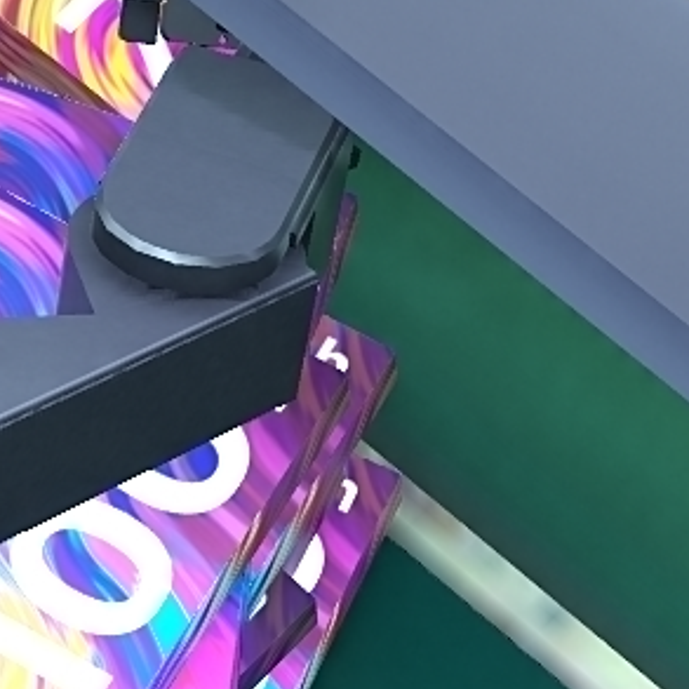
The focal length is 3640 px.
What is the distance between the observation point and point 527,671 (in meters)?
1.900

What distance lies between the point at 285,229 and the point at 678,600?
511 mm

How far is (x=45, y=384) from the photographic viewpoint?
4.628ft

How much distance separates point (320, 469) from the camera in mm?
1794

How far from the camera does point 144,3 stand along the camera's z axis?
6.155ft

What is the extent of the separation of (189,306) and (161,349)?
3.1 cm

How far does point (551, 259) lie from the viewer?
65.9 cm

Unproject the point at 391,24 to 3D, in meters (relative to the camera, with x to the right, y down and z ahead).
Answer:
(0.008, -0.058, 0.659)

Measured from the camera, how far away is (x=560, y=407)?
1973 millimetres

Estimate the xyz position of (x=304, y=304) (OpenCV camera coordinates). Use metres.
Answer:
(-0.017, -0.017, 1.506)

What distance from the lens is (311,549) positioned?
6.205 ft

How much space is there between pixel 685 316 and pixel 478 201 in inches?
1.97

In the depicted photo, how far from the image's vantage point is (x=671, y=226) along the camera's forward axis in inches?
25.26

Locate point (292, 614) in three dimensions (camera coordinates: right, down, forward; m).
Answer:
(-0.026, 0.134, 1.801)

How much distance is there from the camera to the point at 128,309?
1461 millimetres
